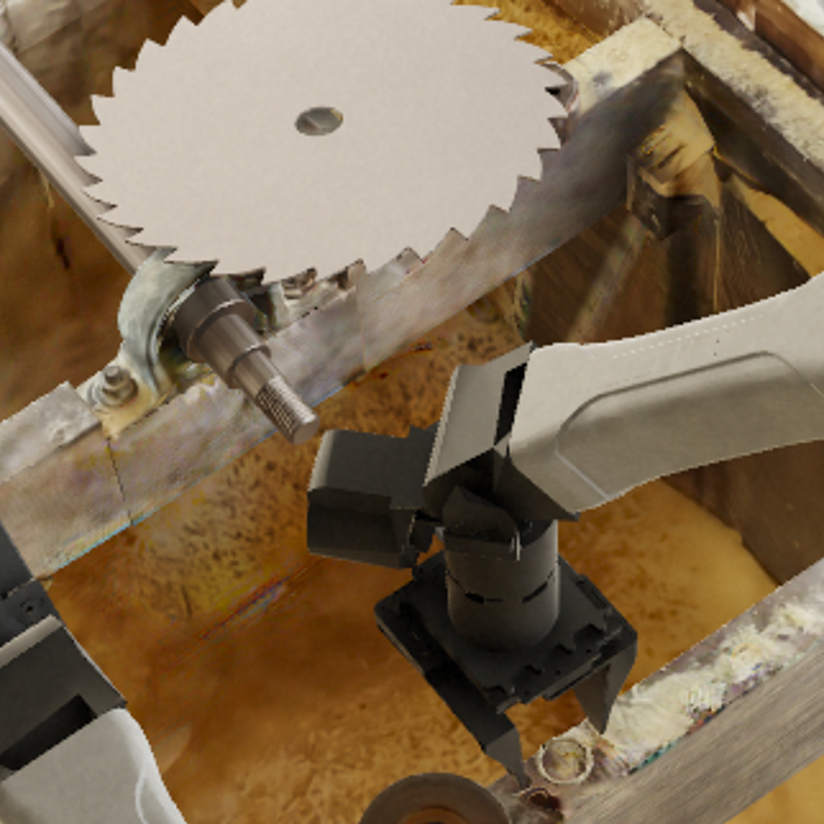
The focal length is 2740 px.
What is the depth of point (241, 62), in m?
1.764
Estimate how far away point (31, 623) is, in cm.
128.3
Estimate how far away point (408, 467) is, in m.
1.344
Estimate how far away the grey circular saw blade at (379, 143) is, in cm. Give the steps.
Real size ≈ 29.5 cm
Opposite edges: (87, 143), (560, 143)
Size in the image = 560 - 87 = 473 px
Depth = focal length · real size / size in the image = 2740 · 29.5 / 473 = 170.9 cm
